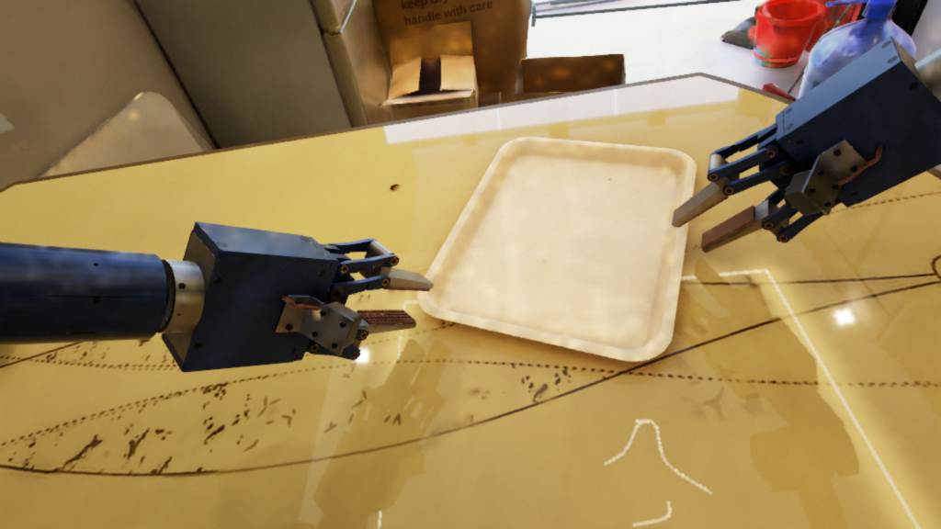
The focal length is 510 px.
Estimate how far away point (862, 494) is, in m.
0.33
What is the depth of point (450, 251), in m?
0.52
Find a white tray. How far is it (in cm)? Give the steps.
Position in the image: (612, 260)
Edge pixels: (453, 227), (683, 260)
Size in pixels = √((683 - 453)² + (260 - 227)²) = 232 px
Physical size ≈ 22.9 cm
Distance = focal length × physical size / size in pixels = 510 × 22.9 / 232 = 50.3 cm
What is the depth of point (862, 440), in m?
0.35
